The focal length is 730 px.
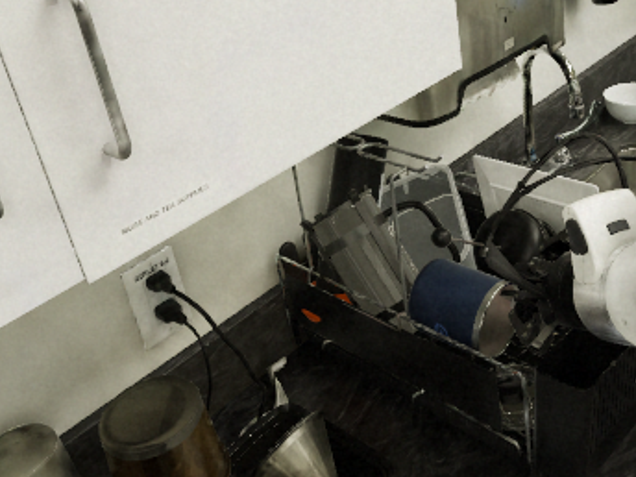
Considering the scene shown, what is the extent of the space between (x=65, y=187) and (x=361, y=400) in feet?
2.069

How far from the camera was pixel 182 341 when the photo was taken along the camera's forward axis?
3.209 ft

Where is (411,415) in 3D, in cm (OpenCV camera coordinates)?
(11.9, 21.7, 95.9)

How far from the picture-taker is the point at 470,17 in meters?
0.870

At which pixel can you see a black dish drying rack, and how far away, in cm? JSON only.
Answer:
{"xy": [440, 372], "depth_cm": 84.2}

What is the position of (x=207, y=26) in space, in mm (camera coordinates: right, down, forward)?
(-74, -143, 484)

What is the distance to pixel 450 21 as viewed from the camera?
654mm

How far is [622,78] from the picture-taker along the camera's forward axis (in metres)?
1.609

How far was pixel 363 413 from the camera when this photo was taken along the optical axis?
3.207 feet

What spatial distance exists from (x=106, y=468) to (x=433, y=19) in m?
0.655

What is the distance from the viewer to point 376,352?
0.925 metres

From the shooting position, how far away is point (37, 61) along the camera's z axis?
1.366 ft

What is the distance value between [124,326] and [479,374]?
41.9 cm

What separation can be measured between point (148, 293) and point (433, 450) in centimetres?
38.8

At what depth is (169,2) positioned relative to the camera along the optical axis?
0.459 m
